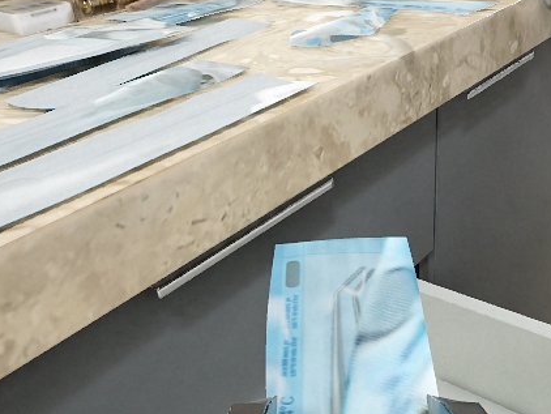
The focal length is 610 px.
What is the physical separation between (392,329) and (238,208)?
12.1 cm

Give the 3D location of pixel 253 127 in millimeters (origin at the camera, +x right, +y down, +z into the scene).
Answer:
(-11, -43, 332)

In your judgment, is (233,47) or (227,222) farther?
(233,47)

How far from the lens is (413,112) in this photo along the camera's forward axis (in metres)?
0.456

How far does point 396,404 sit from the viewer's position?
221 mm

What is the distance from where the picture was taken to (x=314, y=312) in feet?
0.860

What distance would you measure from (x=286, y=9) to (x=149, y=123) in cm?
32.2

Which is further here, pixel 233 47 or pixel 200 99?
pixel 233 47

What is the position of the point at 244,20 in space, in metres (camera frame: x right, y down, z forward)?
(-0.027, -0.171, 0.571)

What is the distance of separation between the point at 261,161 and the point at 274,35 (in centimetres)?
21.1

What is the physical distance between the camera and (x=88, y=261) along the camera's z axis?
0.896ft

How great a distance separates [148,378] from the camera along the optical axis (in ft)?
1.126

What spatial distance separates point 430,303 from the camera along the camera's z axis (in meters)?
0.573

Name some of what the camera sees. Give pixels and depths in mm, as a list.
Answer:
- grey pouch [30, 131]: 347 mm
- crumpled blue pouch [377, 16]: 526 mm

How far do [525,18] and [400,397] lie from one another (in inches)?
18.65

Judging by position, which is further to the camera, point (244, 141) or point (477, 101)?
point (477, 101)

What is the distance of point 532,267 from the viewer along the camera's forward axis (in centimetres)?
87.1

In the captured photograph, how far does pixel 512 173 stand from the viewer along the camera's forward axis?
70.7 cm
